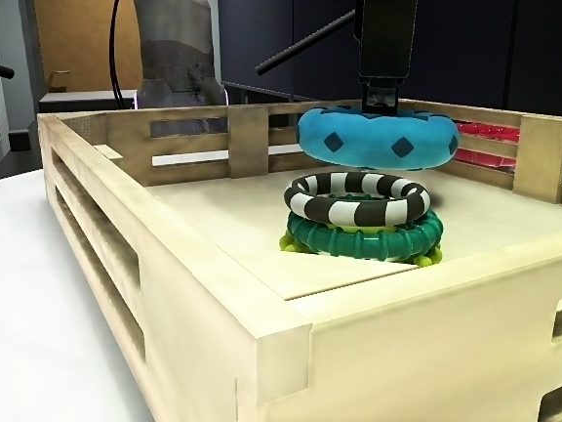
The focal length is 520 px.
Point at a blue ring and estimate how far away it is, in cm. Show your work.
Location: (403, 143)
Edges: (295, 134), (459, 143)
Size in the image = √((459 − 295)² + (143 − 134)²) = 164 px
Real size ≈ 9.2 cm
Distance = focal length × real size ÷ size in the image = 520 × 9.2 ÷ 164 = 29.2 cm
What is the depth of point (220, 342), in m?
0.08
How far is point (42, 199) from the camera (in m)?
0.33
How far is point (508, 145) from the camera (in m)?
0.35
